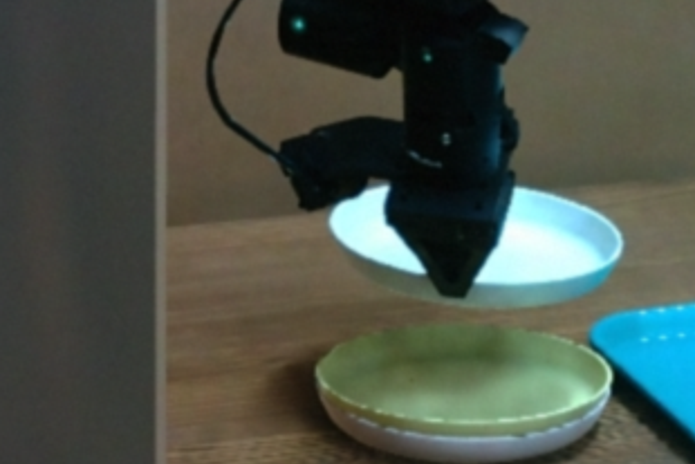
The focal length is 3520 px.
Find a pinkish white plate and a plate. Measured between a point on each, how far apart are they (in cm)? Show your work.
Pinkish white plate: at (368, 431), depth ≈ 214.3 cm
Plate: at (503, 393), depth ≈ 222.7 cm
Offset across the image ≈ 8.1 cm
Depth offset = 222.7 - 214.3 = 8.4 cm
Straight-line distance = sqrt(offset across the image^2 + depth offset^2) = sqrt(8.1^2 + 8.4^2) = 11.7 cm
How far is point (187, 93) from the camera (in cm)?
251.8
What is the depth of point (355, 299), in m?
2.393
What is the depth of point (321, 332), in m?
2.333
